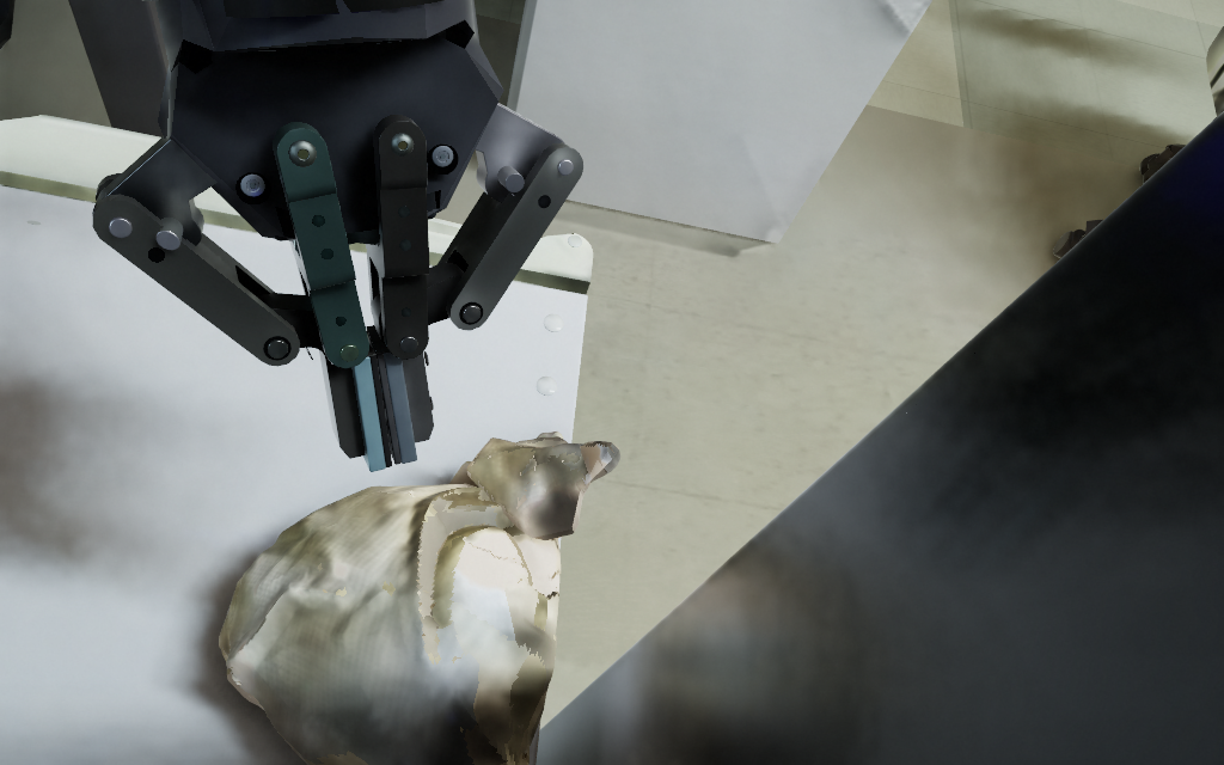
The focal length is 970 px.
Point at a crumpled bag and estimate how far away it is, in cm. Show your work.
Pixel: (440, 623)
Endpoints: (270, 546), (555, 632)
Apparent size = √((555 − 270)² + (632 − 546)²) = 298 px
Actual size ≈ 11.7 cm
Distance from the camera = focal length × actual size ÷ apparent size = 970 × 11.7 ÷ 298 = 38.1 cm
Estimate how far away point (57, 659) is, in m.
0.379
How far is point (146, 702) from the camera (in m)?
0.379
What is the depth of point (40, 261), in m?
0.452
